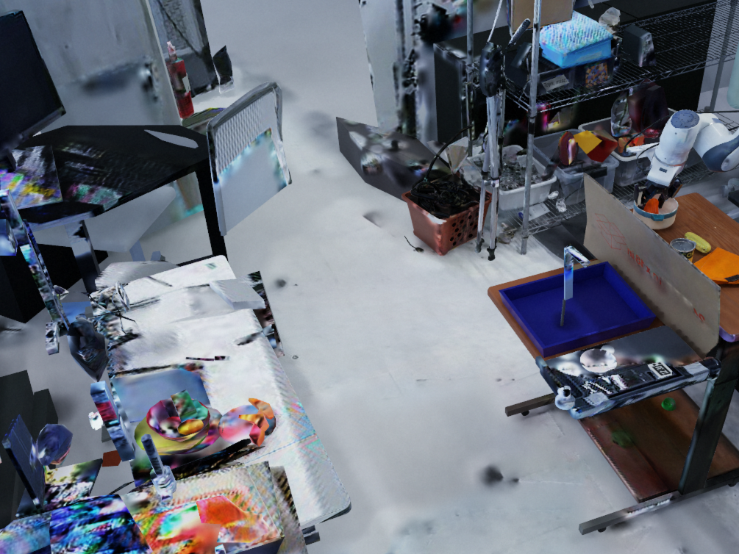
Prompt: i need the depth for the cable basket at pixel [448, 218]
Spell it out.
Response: three hundred thirty-five centimetres

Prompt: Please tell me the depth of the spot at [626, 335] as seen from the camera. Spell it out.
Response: two hundred eight centimetres

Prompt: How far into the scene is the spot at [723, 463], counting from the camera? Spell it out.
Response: two hundred forty centimetres

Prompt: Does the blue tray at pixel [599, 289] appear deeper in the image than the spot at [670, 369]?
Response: yes

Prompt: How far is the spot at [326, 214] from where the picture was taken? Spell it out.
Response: three hundred eighty-nine centimetres

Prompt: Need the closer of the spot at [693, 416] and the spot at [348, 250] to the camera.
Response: the spot at [693, 416]

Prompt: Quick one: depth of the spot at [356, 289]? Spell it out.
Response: three hundred thirty-seven centimetres

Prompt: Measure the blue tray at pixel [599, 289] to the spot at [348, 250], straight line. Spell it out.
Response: one hundred fifty-nine centimetres

